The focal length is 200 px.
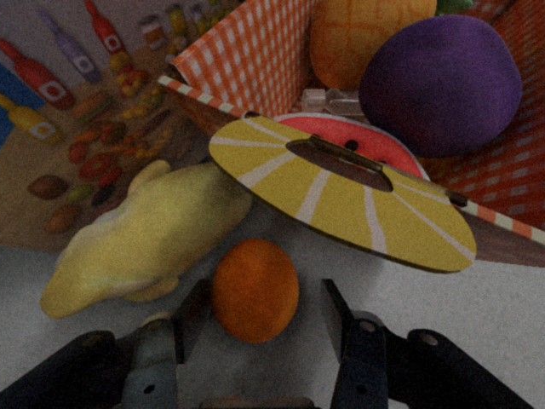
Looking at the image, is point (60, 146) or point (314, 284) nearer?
point (60, 146)

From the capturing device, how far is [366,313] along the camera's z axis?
8.9cm

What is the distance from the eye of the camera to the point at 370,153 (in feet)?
0.402

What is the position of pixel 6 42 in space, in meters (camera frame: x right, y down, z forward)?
(-0.092, -0.056, 0.068)

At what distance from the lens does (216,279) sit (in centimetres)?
11.2

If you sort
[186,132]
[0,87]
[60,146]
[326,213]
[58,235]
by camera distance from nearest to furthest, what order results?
[326,213] → [0,87] → [60,146] → [58,235] → [186,132]

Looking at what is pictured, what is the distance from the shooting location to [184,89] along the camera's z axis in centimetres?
8.5

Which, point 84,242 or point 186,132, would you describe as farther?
point 186,132

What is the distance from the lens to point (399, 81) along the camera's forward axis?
109 mm

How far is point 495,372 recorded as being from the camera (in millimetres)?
126

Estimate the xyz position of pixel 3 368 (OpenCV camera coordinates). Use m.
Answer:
(-0.167, 0.102, 0.123)

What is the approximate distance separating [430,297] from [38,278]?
0.288m

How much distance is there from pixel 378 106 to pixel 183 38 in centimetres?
12.4

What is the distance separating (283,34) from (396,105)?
0.103 m

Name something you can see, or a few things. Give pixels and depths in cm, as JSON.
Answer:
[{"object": "yellow banana plushie", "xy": [146, 233], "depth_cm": 10.2}, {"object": "purple oval toy", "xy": [467, 83], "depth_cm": 9.7}, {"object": "orange plushie", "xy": [261, 279], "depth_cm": 10.9}]

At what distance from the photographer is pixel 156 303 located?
139 millimetres

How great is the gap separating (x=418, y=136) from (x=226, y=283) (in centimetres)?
14.0

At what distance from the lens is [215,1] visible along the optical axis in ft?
0.382
